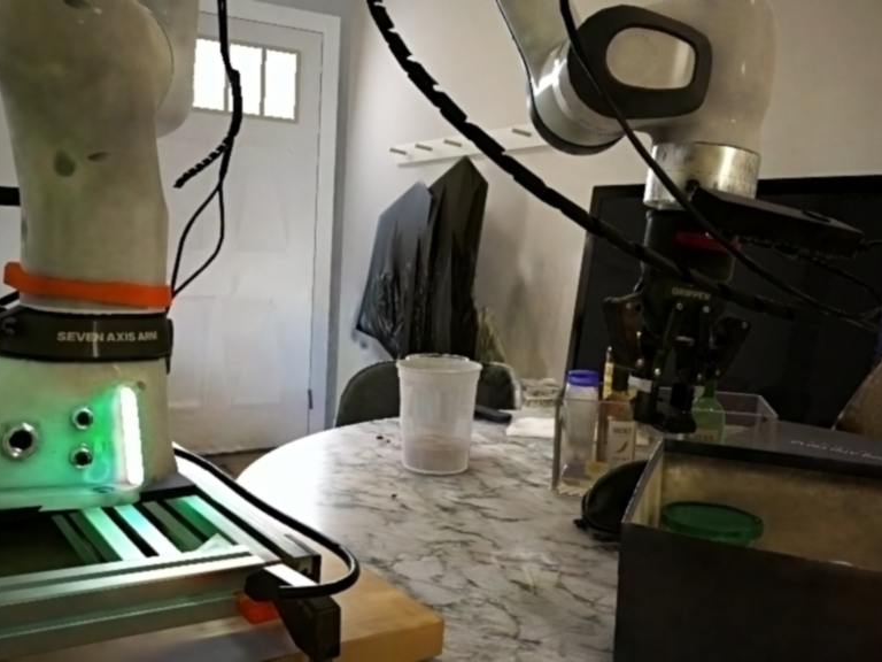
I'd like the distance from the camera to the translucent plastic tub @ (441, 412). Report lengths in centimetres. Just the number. 109.1
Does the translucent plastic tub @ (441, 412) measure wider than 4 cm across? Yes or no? yes
